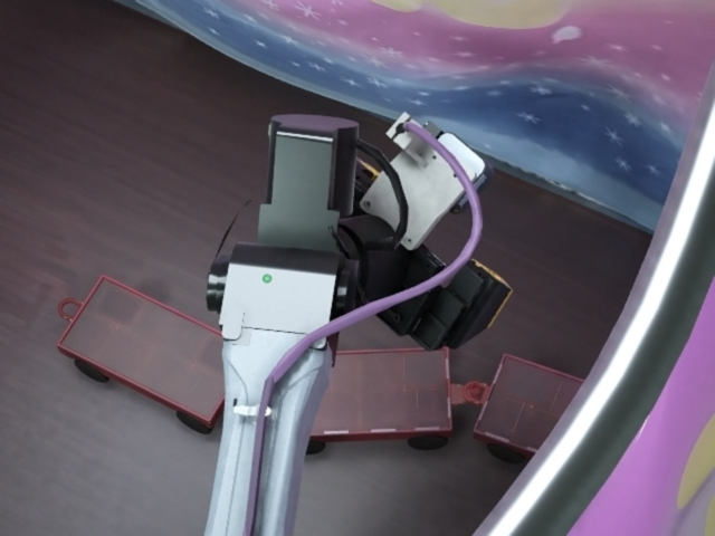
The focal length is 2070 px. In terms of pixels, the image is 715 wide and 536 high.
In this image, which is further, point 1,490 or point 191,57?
point 191,57

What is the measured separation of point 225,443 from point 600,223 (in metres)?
0.65

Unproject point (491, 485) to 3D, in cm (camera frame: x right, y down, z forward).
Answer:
(10.9, 17.7, 168.5)

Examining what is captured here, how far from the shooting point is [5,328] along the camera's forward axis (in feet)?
5.81

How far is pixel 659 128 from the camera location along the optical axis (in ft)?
5.21

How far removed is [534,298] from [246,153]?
0.951 ft

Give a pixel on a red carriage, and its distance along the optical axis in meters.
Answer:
(108, 327), 1.717 meters

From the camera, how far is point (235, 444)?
121.7cm

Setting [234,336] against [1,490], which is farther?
[1,490]

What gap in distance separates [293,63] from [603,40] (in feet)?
1.02

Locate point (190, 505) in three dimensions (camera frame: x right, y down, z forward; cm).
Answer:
(-13.6, 19.4, 169.0)

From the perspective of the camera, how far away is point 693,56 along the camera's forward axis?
146.9 cm

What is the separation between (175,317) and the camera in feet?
5.63

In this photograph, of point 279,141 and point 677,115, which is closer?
point 279,141

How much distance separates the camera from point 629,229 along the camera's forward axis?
1.78 m

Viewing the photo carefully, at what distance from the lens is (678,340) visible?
0.54 metres

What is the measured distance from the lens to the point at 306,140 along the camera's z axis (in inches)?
50.78

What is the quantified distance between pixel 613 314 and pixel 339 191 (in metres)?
0.49
